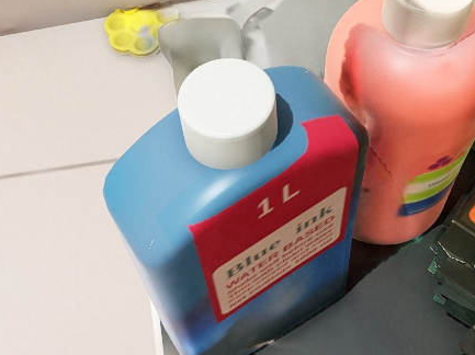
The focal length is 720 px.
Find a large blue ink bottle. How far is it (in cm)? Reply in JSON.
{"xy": [270, 274], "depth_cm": 32.7}
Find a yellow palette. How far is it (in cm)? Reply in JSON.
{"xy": [131, 34], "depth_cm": 86.6}
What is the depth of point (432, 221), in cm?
41.8
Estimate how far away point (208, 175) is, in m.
0.25
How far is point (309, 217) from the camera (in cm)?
30.0
